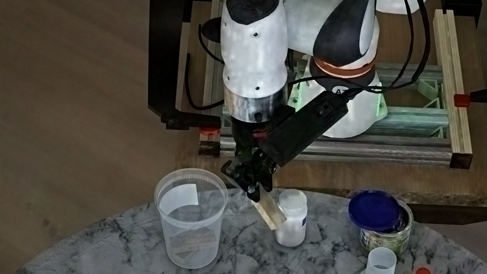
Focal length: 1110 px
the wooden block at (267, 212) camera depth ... 1.7 metres.
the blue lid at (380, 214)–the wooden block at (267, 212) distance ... 0.3 metres.
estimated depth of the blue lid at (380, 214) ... 1.8 metres.
